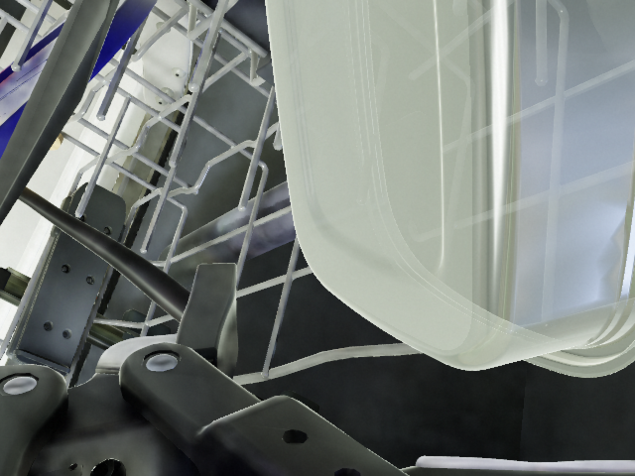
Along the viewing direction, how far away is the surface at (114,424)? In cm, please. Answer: 10.6
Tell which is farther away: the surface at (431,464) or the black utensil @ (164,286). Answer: black utensil @ (164,286)
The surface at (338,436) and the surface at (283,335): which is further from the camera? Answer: surface at (283,335)
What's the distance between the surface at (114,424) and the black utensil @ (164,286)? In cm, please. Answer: 37.3
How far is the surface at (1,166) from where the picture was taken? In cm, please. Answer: 7.4
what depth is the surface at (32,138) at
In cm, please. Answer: 7.3
